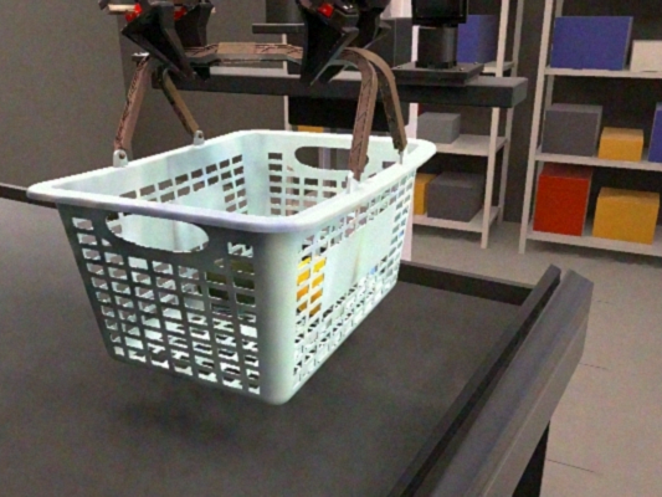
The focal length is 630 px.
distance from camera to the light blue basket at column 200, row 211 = 49.9 cm.
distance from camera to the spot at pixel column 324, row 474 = 56.7 cm.
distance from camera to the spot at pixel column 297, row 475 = 56.6 cm.
